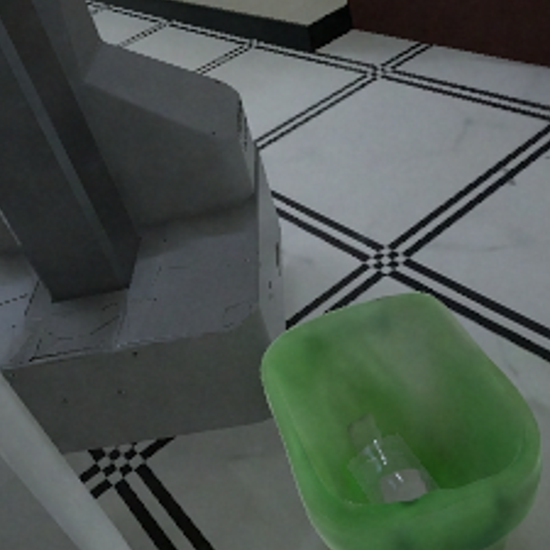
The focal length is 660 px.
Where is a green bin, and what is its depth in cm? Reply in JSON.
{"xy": [424, 382], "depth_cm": 86.0}
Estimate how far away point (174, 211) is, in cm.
103.3
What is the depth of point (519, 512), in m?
0.614
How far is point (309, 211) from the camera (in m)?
1.423
